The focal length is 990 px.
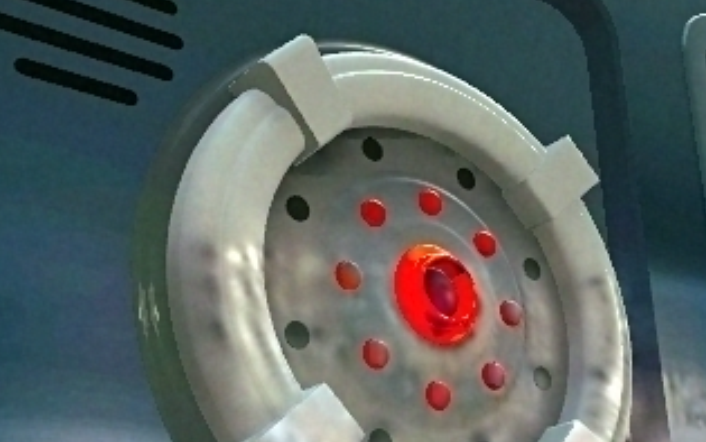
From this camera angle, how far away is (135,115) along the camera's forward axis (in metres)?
0.137

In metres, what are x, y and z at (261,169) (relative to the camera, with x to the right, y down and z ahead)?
(-0.012, -0.007, 0.135)

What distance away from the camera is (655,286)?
18.5 centimetres

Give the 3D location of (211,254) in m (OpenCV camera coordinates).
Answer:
(-0.018, 0.004, 0.127)

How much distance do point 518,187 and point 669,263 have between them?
43 millimetres

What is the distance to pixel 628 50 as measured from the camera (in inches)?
8.21

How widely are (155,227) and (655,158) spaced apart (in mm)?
112

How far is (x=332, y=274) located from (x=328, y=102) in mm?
25

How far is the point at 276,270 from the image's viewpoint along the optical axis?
0.139 meters

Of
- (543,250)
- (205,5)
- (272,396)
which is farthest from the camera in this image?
(543,250)

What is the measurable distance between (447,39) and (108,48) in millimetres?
66

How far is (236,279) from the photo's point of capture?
0.416 ft

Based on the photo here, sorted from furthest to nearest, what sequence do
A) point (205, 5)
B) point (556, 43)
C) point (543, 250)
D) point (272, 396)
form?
point (556, 43) > point (543, 250) > point (205, 5) > point (272, 396)

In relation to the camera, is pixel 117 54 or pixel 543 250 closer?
pixel 117 54

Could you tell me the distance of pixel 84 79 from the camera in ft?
0.441

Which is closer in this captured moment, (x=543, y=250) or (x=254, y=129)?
(x=254, y=129)

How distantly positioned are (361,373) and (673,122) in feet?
0.345

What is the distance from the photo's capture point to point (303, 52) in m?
0.143

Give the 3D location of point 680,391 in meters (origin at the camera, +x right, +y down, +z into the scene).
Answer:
(0.060, 0.031, 0.179)

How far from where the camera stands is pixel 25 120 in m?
0.128

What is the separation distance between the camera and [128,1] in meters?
0.143
